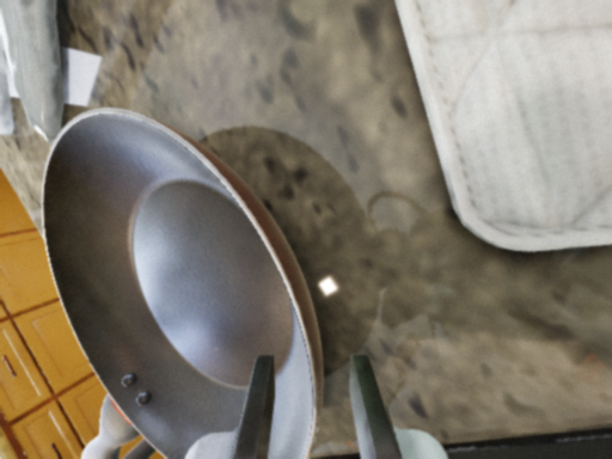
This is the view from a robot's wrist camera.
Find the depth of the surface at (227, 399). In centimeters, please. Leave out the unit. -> 17.8
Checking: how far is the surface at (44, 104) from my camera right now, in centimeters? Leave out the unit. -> 19.3
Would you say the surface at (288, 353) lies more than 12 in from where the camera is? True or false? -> false
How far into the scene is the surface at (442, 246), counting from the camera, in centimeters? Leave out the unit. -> 10.2
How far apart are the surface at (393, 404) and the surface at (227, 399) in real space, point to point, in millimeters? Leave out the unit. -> 109
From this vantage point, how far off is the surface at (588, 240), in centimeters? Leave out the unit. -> 7.5
